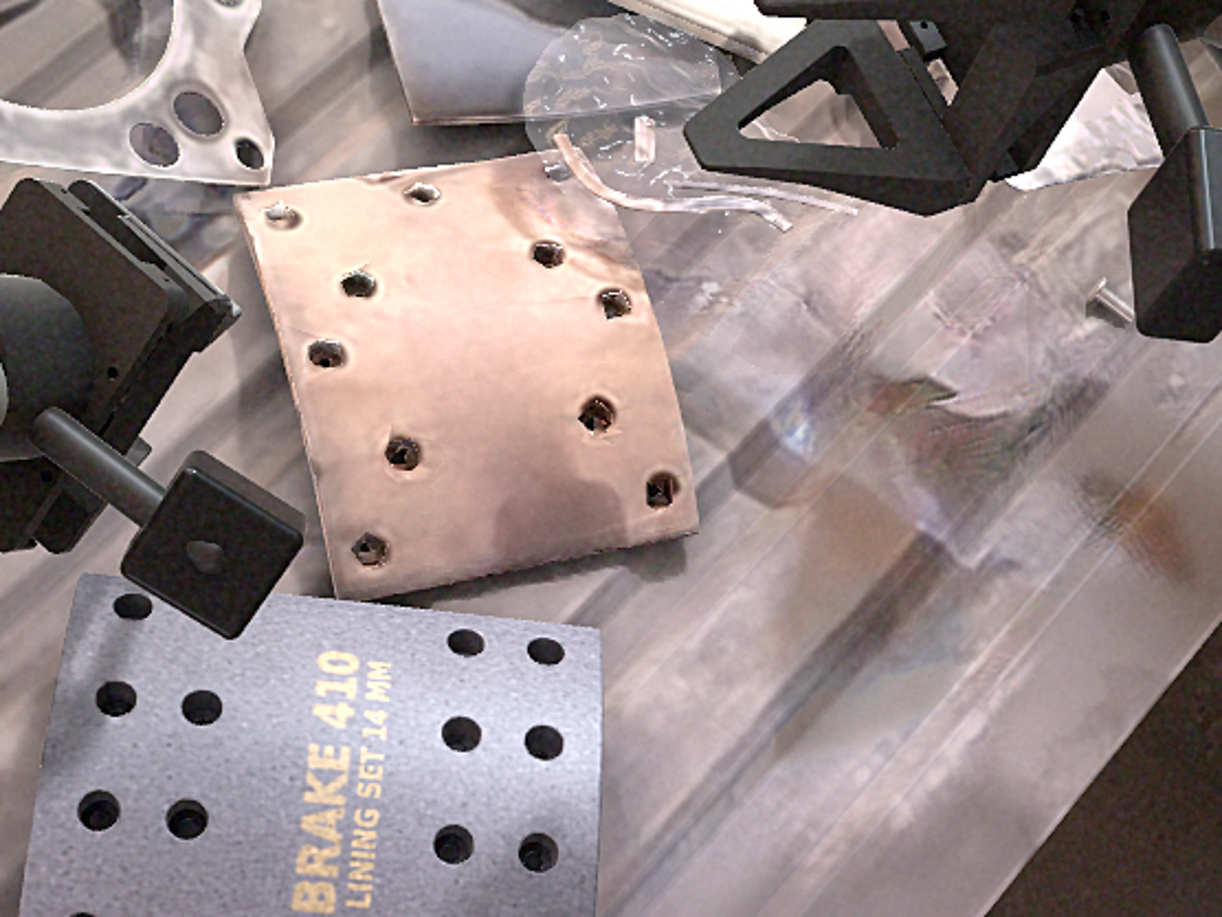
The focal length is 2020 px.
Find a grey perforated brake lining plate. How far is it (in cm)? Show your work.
Pixel: (359, 700)
Opposite edges: (39, 771), (599, 822)
Apparent size = √((599 - 39)² + (822 - 771)²) = 562 px
Physical size ≈ 19.7 cm
Depth = focal length · physical size / apparent size = 2020 · 19.7 / 562 = 70.8 cm
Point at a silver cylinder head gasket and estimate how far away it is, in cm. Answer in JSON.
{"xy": [207, 42], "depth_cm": 84.3}
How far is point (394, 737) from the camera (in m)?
0.726
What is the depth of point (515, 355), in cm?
79.7
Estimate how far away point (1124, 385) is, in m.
0.887
